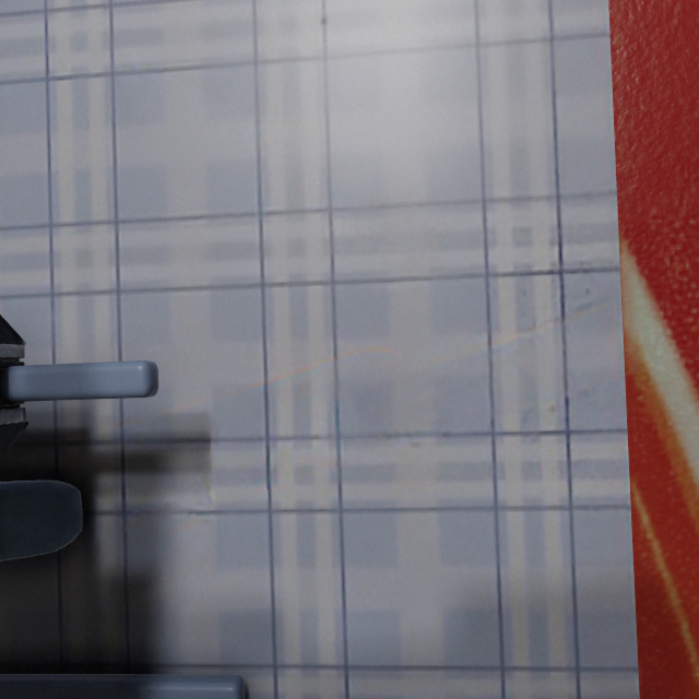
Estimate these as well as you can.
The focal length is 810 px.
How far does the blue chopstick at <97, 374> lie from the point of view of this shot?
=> 15.4 cm
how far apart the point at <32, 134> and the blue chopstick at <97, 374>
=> 7.6 cm
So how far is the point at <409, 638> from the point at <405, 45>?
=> 13.5 cm
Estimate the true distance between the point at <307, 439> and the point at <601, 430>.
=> 6.6 cm
